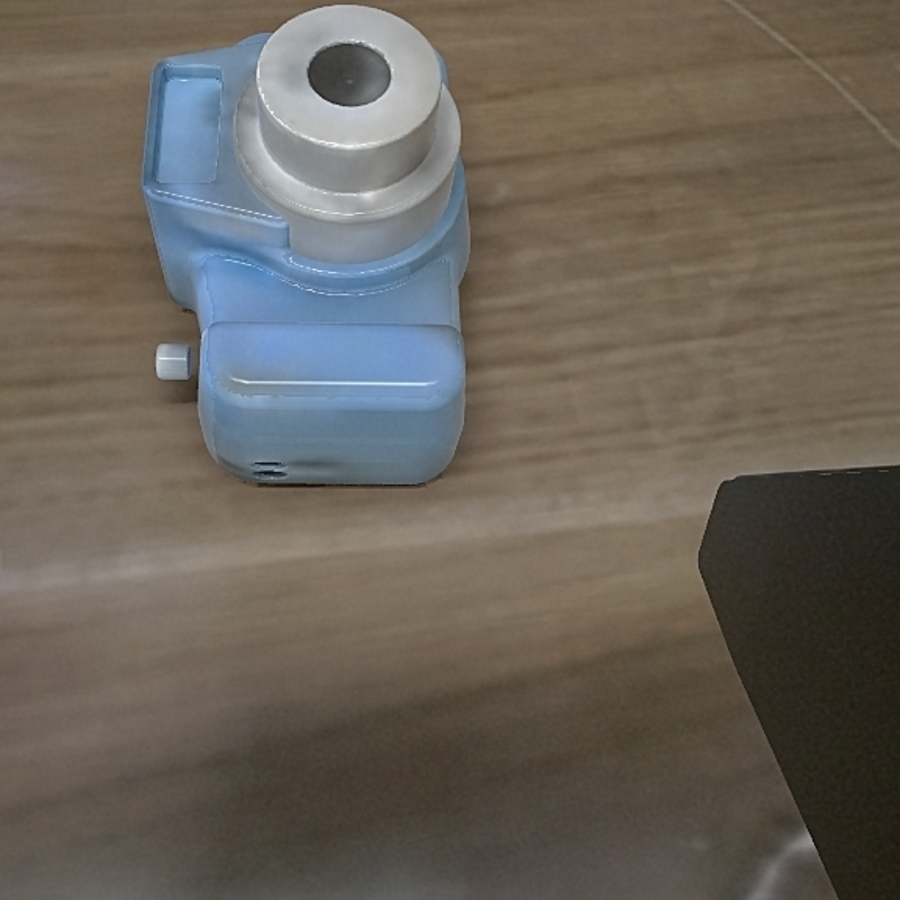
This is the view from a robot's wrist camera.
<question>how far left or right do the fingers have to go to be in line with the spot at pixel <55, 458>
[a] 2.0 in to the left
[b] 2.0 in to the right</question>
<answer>a</answer>
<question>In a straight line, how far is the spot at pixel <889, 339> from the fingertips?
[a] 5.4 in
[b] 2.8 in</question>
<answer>a</answer>
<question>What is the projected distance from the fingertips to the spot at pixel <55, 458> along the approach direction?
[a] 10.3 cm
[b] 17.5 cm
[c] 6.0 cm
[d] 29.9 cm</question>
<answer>c</answer>
